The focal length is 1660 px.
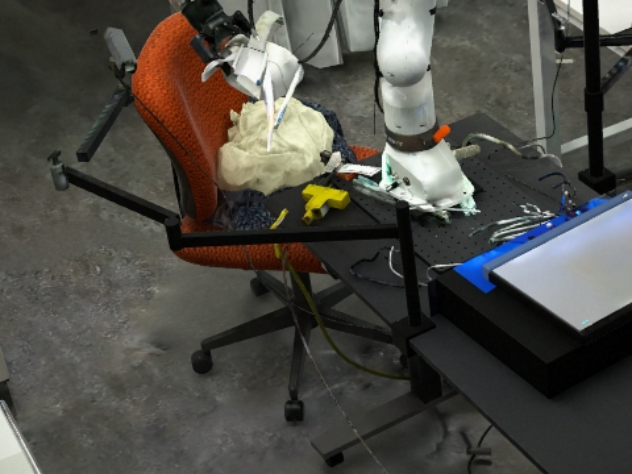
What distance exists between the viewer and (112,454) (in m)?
4.25

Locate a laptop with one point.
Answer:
[606, 292]

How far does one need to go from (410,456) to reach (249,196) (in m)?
0.75

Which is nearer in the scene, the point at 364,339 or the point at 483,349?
the point at 483,349

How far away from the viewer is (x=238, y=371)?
4.46 m

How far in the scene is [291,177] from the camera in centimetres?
405.9

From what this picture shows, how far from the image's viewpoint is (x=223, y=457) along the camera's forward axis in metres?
4.18

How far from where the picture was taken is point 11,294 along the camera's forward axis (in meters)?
4.90

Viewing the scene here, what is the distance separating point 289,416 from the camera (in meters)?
4.23

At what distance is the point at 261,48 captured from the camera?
3.36m

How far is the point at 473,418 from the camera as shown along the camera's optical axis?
13.728 feet

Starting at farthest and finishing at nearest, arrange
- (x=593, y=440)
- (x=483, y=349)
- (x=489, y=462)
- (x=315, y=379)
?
(x=315, y=379), (x=489, y=462), (x=483, y=349), (x=593, y=440)

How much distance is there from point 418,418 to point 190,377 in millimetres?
654

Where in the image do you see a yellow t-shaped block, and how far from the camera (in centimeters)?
(320, 195), 368.0 centimeters

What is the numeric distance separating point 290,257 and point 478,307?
90.8 centimetres

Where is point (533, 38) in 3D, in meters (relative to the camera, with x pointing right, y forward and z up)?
(0.600, 4.563, 0.545)

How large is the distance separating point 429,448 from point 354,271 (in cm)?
79.9

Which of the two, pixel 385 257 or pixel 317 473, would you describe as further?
pixel 317 473

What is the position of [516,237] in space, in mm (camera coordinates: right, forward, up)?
(406, 3355, -1)
